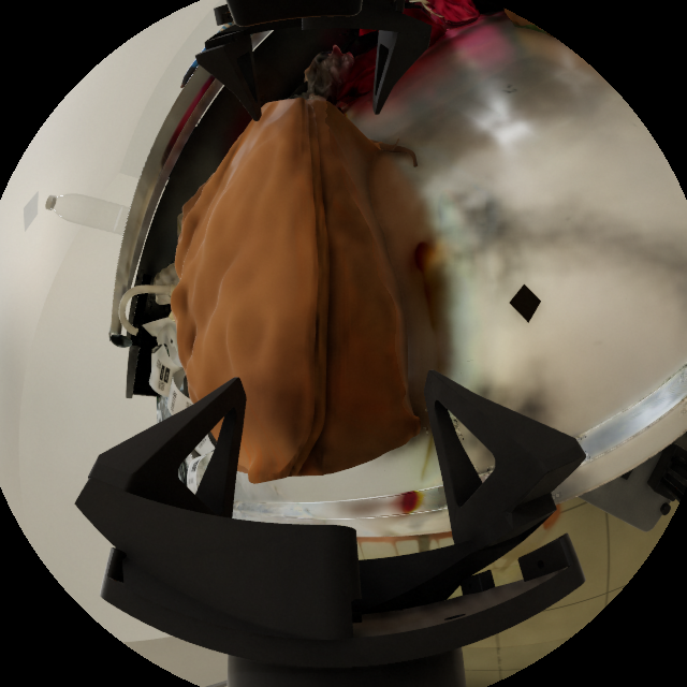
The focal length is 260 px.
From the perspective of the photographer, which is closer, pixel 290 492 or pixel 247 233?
pixel 247 233

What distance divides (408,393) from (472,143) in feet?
0.75

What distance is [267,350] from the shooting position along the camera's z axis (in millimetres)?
120

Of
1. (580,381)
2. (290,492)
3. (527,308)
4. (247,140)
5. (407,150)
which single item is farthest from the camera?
(290,492)

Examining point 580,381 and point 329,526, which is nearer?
point 329,526

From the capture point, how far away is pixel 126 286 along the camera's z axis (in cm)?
39.4

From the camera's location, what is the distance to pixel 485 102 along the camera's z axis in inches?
5.80

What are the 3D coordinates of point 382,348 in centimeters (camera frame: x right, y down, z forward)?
(2.1, 0.3, 13.7)

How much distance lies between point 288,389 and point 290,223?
87mm

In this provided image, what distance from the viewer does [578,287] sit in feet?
0.35

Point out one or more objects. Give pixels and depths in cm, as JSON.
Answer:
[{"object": "clear plastic bottle", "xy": [86, 215], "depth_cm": 26.1}, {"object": "curved cream tube", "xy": [144, 289], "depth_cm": 41.9}, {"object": "small black scrap", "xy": [527, 302], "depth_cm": 13.0}, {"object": "brown folded fabric", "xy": [222, 293], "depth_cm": 15.2}]

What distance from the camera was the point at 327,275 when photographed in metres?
0.12

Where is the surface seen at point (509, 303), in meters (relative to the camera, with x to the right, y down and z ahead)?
(0.106, -0.026, 0.139)

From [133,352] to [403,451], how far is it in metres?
0.82

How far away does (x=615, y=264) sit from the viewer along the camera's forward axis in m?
0.09

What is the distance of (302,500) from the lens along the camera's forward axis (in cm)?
23.8

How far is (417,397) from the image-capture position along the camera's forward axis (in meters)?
0.18

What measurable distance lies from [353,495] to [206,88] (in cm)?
48.0
